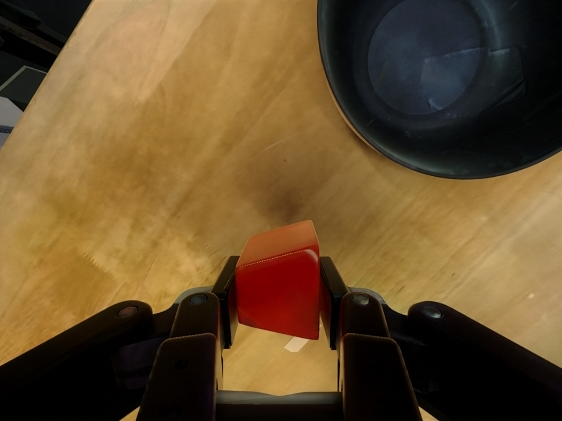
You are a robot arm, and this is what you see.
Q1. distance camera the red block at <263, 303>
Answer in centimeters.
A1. About 9.5 cm from the camera.

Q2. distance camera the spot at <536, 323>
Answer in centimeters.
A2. About 23.4 cm from the camera.

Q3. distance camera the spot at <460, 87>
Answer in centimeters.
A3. About 19.1 cm from the camera.

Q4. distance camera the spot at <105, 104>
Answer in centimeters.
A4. About 20.3 cm from the camera.

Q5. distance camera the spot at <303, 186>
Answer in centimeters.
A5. About 21.3 cm from the camera.

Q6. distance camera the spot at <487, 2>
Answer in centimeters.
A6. About 17.9 cm from the camera.

